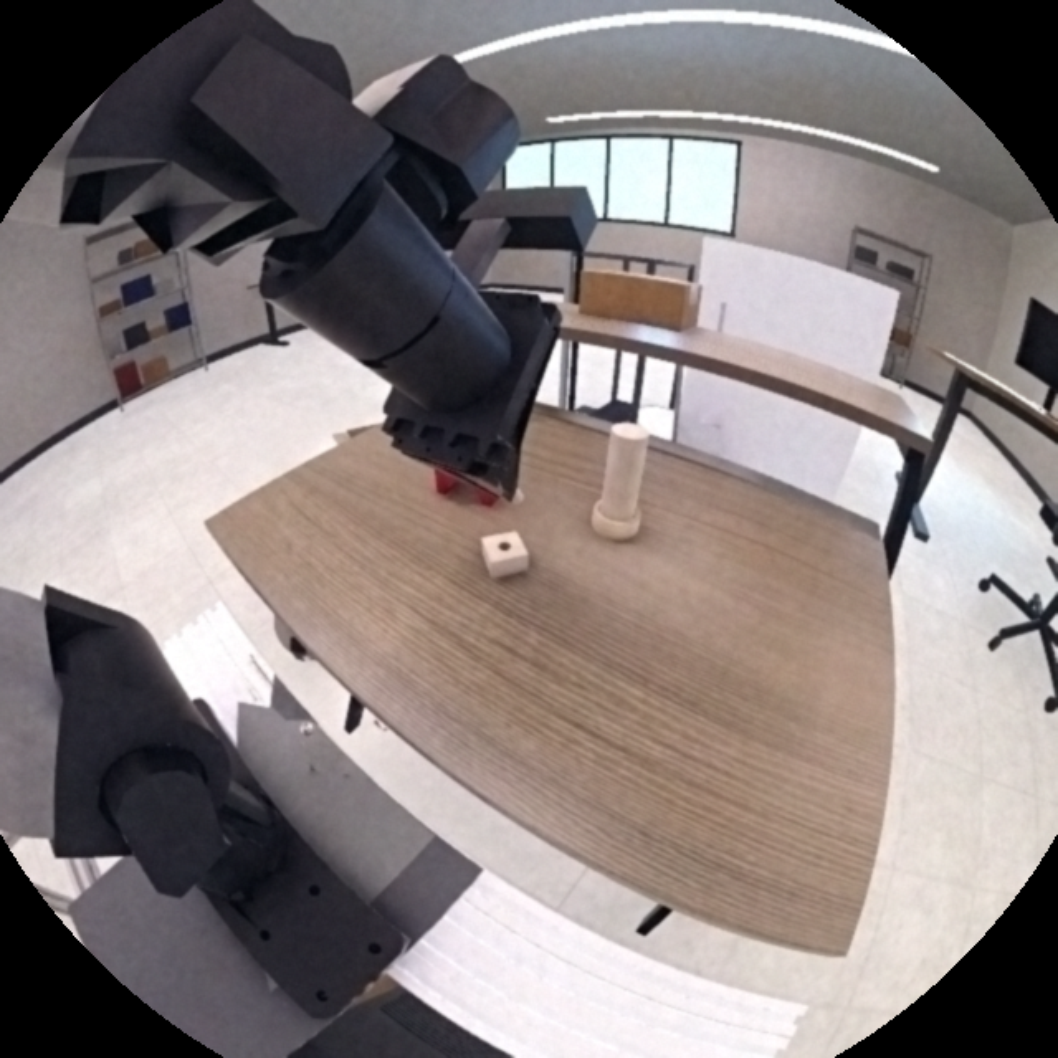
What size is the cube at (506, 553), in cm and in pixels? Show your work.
Physical size ≈ 3.1 cm
Endpoints: (484, 558), (525, 549)
Size in pixels = √((525 − 484)² + (558 − 549)²) = 42 px
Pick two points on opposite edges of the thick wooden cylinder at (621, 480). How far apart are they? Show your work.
Physical size ≈ 8.1 cm
Endpoints: (615, 520), (631, 423)
Size in pixels = √((631 − 615)² + (520 − 423)²) = 98 px
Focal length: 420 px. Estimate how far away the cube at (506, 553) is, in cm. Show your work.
Distance from the camera = focal length × physical size ÷ size in pixels = 420 × 3.1 ÷ 42 = 31.0 cm
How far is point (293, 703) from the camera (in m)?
0.224
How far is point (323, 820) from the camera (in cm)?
16.8
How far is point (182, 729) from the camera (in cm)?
8.3
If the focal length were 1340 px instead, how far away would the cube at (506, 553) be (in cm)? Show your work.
Distance from the camera = focal length × physical size ÷ size in pixels = 1340 × 3.1 ÷ 42 = 98.9 cm
